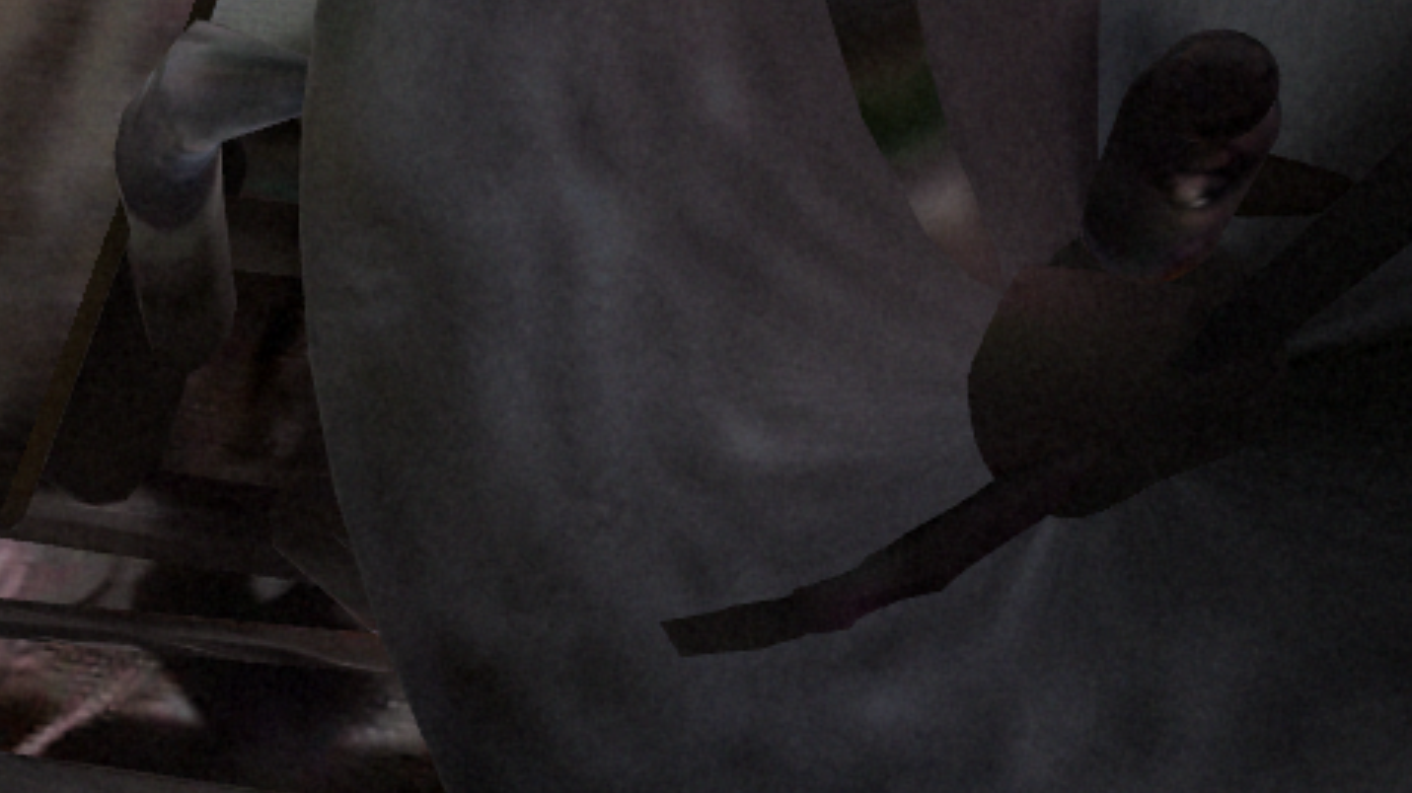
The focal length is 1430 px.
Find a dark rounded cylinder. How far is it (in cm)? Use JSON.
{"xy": [1203, 105], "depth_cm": 25.5}
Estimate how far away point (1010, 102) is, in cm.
32.0
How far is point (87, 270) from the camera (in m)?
0.262
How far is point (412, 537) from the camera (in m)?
0.157
